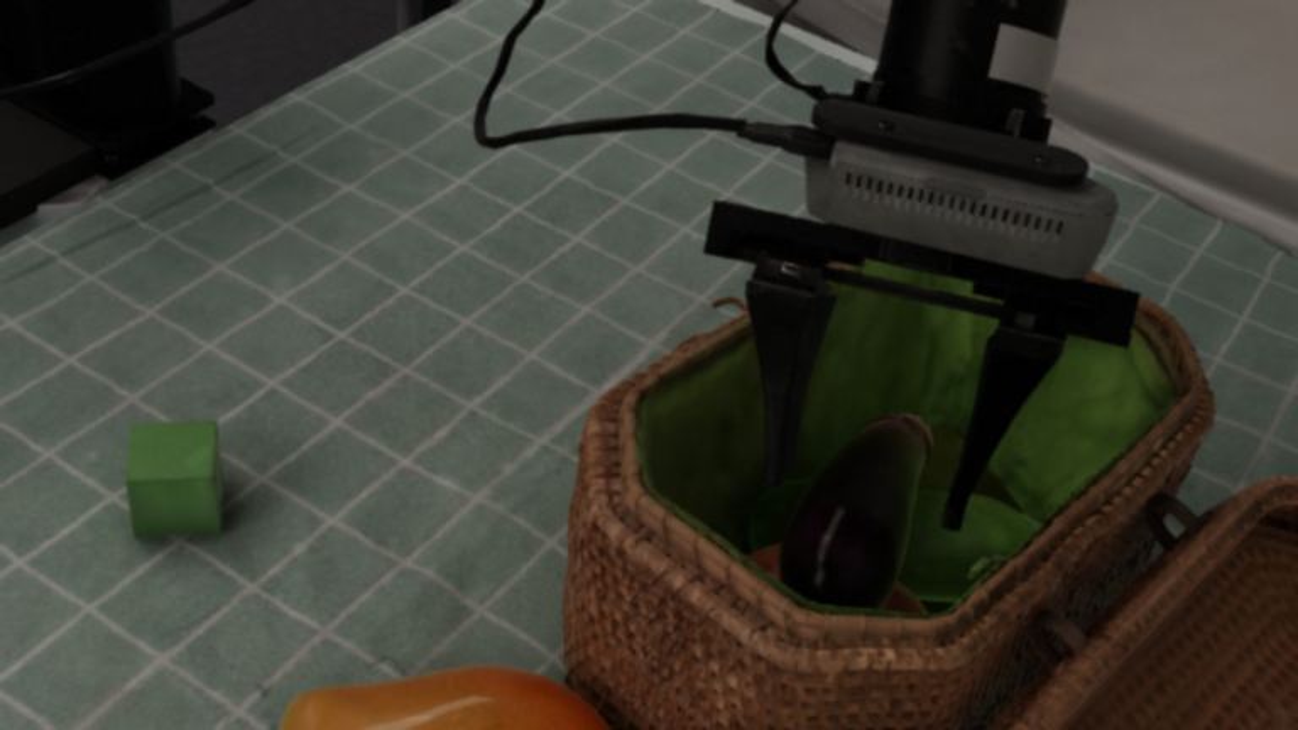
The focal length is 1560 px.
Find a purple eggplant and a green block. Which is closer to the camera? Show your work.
Purple eggplant: at (876, 475), depth ≈ 55.9 cm
Green block: at (169, 497), depth ≈ 63.0 cm
Comparison: 55.9 < 63.0
Closer: purple eggplant
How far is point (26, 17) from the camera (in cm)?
81.9
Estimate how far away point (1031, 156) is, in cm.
44.2
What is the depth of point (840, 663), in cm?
48.3
